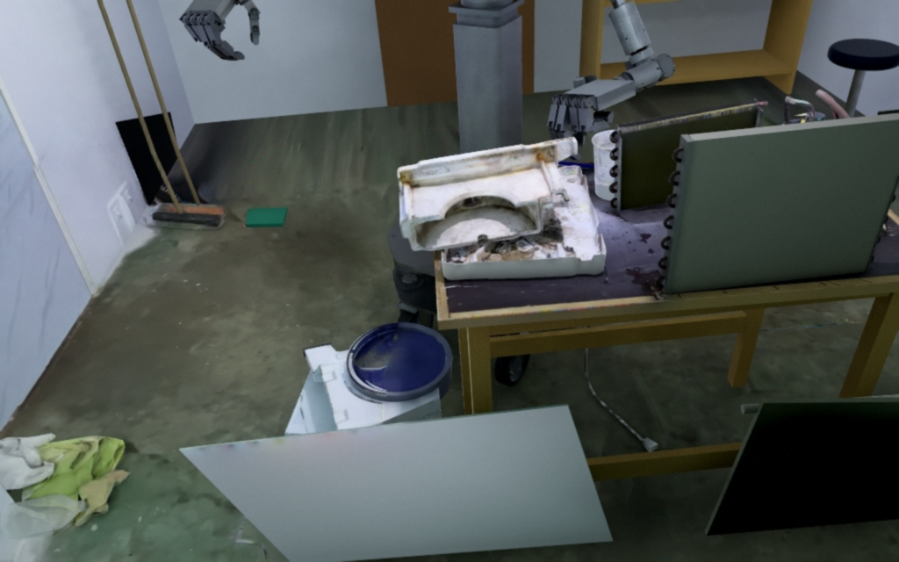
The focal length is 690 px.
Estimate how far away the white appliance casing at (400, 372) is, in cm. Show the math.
True span ~ 30.0 cm
Edges: (326, 391), (452, 359)
Span in the image = sqrt((452 - 326)**2 + (391 - 359)**2) = 130 px
Depth = focal length * true span / span in the image = 690 * 30.0 / 130 = 159.2 cm
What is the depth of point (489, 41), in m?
1.773
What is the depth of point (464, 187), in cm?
141.1
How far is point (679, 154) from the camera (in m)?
1.109
